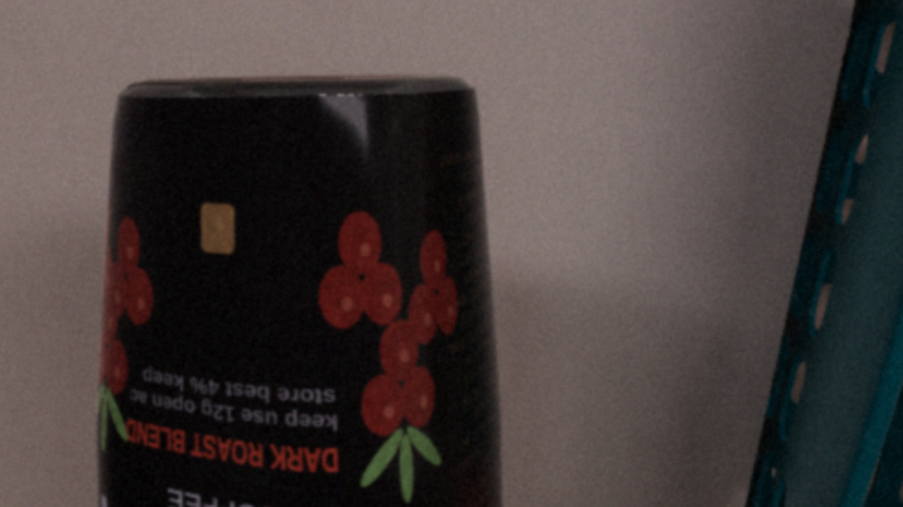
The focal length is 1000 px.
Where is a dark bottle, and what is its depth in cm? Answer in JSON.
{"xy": [351, 364], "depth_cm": 14.3}
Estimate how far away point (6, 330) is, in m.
0.310
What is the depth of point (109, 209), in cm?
16.2
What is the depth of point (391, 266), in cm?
14.5
